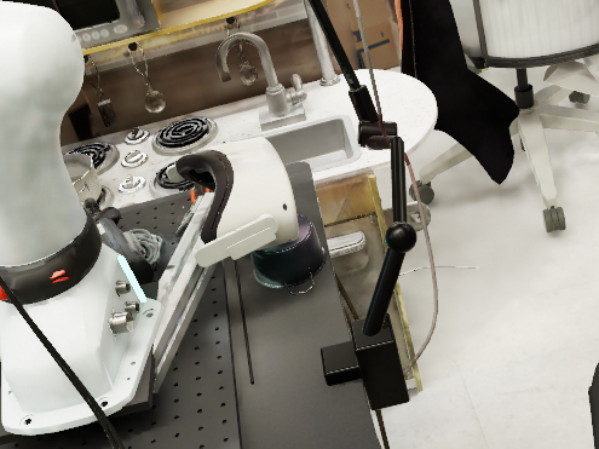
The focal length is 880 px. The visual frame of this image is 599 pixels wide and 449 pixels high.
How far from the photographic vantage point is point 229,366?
0.99m

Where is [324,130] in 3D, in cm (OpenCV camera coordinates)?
(5.0, -18.2, 171.4)

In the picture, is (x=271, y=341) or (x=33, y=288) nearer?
(x=33, y=288)

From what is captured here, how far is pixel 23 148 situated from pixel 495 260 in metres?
1.50

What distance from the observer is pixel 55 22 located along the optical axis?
0.80 meters

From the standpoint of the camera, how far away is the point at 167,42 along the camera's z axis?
1.76 metres

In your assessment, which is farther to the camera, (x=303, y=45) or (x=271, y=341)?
(x=303, y=45)

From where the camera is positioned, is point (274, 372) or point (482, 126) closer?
point (274, 372)

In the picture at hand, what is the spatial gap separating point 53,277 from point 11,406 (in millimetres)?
153

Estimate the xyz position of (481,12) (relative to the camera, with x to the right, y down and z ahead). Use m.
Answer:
(0.418, -0.488, 2.024)

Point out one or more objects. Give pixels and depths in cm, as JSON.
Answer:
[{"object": "white vr headset", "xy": [247, 193], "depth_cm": 100.2}]

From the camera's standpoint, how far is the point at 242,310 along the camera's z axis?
1073 millimetres

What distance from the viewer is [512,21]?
2.02 metres

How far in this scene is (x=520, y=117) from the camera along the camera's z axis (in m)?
2.32

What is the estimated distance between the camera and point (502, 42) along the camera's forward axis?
204.8 centimetres

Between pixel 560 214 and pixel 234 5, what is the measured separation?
3.207ft

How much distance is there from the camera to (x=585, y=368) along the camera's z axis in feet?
5.88

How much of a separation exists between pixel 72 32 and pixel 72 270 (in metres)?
0.24
